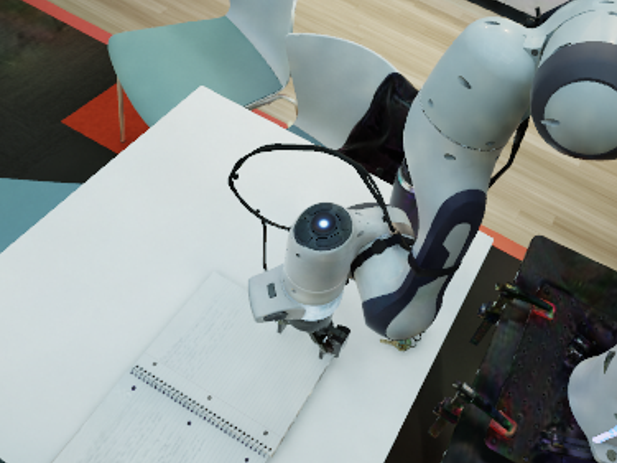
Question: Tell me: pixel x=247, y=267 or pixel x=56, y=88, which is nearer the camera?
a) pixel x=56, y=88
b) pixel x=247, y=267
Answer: b

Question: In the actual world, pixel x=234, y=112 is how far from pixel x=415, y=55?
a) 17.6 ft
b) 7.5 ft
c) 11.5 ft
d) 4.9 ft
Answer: d

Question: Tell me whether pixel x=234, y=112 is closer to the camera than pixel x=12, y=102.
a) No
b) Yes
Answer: b

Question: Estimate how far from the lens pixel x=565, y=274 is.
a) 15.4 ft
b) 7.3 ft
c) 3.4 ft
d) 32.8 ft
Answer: c

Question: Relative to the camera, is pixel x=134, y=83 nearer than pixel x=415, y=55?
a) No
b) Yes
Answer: b

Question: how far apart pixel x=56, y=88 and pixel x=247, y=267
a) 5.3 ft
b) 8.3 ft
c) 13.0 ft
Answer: a

